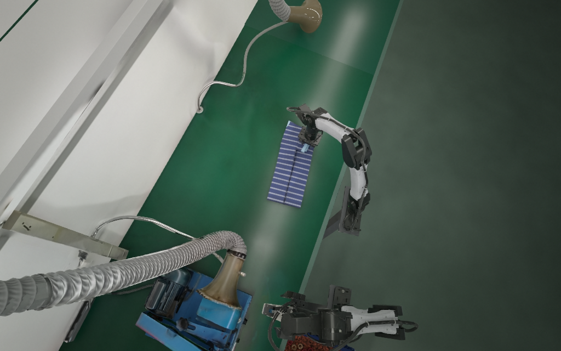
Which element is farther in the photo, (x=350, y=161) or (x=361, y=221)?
(x=361, y=221)

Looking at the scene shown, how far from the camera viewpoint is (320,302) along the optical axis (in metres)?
2.107

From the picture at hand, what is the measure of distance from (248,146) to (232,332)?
818mm

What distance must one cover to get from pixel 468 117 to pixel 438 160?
52.1 cm

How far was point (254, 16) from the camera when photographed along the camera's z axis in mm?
1864

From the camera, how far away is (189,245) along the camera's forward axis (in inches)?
43.97

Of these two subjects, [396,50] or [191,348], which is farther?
[396,50]

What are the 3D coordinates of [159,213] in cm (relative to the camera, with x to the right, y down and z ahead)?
(-53.3, 16.6, 144.4)

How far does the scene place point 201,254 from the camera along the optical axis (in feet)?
3.761

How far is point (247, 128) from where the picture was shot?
162.5 centimetres

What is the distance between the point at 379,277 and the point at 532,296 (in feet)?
3.554

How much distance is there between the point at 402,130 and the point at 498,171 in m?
0.809

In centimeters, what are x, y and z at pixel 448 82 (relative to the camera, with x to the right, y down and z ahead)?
(144.3, -79.5, 280.3)

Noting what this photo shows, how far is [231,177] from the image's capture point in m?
1.531

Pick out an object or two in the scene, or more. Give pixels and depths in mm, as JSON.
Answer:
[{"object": "grey ribbed extraction duct", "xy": [86, 280], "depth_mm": 697}, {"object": "brown extraction funnel", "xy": [223, 284], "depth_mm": 1188}, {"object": "grey flexible extraction hose", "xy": [13, 288], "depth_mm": 585}]

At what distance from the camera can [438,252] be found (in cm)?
229.5

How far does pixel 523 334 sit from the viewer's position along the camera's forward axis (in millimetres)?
2166

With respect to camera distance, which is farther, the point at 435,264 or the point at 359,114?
the point at 435,264
